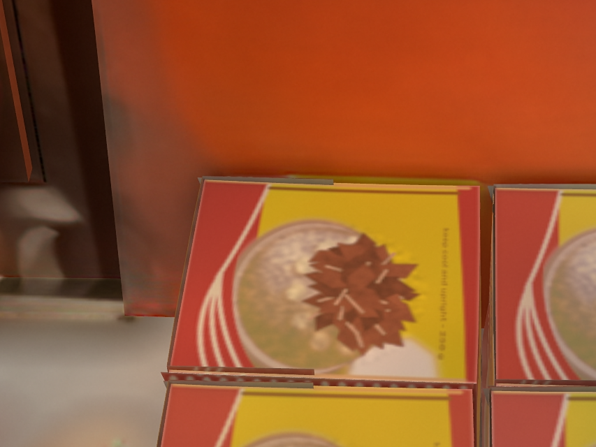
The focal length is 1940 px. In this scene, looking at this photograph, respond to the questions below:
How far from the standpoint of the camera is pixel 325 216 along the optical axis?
0.74 meters

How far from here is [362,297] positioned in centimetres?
70.2

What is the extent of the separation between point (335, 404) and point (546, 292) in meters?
0.09

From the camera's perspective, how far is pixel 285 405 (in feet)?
2.18

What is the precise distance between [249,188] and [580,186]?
0.13 metres

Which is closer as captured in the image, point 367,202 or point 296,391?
point 296,391

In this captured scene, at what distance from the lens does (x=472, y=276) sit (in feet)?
2.33

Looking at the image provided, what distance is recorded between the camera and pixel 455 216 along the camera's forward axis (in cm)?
73.4

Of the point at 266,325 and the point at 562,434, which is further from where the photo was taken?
the point at 266,325

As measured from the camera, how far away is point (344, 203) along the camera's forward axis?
741 millimetres

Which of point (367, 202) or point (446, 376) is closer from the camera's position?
point (446, 376)

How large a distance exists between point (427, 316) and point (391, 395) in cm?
4.1

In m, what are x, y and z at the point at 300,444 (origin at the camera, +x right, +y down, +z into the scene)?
(0.001, 0.074, 0.651)

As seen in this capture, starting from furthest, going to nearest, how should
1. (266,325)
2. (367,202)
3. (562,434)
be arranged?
(367,202), (266,325), (562,434)

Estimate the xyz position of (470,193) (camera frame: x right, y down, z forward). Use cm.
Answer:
(6.6, -1.2, 74.4)

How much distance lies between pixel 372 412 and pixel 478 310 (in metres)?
0.06

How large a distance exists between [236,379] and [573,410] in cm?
11.7

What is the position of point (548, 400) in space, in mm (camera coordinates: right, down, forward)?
(85, 60, 661)

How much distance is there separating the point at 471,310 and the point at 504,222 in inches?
2.00

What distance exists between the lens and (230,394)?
0.67 meters

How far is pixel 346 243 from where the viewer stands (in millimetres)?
724

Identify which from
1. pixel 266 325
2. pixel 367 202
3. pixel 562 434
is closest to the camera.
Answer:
pixel 562 434

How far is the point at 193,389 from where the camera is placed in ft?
2.21
